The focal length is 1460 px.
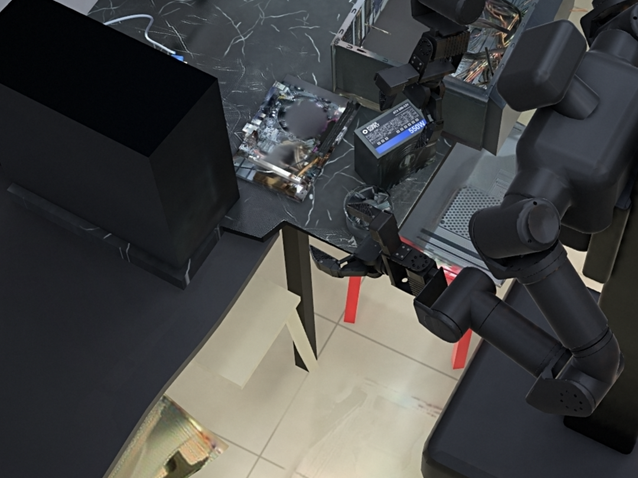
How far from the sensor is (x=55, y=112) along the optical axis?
8.390ft

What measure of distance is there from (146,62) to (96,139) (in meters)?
0.167

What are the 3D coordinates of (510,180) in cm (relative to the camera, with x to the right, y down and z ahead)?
(43.8, -13.3, 334.6)

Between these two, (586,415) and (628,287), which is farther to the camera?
(628,287)

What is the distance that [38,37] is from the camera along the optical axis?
2633mm

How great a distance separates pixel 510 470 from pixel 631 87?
1122 mm

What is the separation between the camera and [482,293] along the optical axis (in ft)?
8.330

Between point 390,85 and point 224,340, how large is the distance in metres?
0.831

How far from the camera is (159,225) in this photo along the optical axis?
2735 mm

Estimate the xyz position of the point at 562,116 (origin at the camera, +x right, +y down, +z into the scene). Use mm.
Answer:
(399, -201, 2400)

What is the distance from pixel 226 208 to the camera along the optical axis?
9.562 ft

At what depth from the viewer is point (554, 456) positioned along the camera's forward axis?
3246 mm

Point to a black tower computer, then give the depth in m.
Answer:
(146, 183), 2.602 m

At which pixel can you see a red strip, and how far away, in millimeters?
(350, 313), 3666 millimeters

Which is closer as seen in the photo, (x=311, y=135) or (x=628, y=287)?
(x=628, y=287)

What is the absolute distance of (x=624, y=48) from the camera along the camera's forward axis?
8.157ft

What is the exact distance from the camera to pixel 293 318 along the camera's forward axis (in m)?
3.345

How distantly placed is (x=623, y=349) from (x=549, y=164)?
62.5 cm

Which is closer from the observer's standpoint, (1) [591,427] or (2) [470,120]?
(2) [470,120]

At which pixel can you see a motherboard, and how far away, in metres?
(303, 133), 3.009 metres
